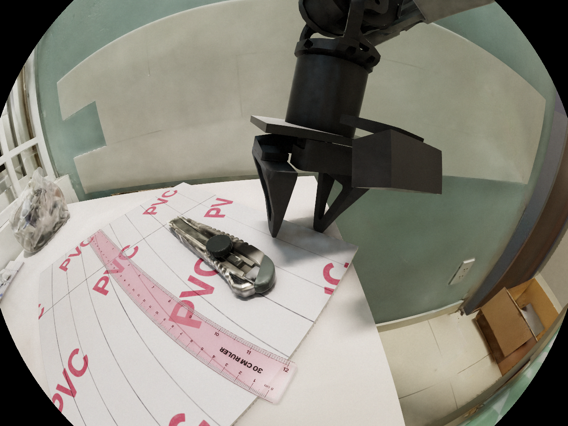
Q: Depth estimate for the spot at (270, 322), please. Tell me briefly.
A: I'd estimate 12.6 cm.
Q: Give me the range from the camera to the spot at (400, 333). Tell me briefly.
A: The camera is 72.5 cm from the spot at (400, 333).
Q: In this picture, how far from the camera is the white board near (127, 361)? Tell me briefly.
A: Maybe 8.8 cm.
Q: Is the spot at (220, 305) in front of the pink plastic ruler near (260, 368), as seen from the camera?
A: no
Q: Need depth of the spot at (300, 68) from the camera. Tell me briefly.
A: The spot at (300, 68) sits about 12.1 cm away.
Q: Camera distance of the spot at (270, 403)? Tell me briefly.
A: 8.2 cm.
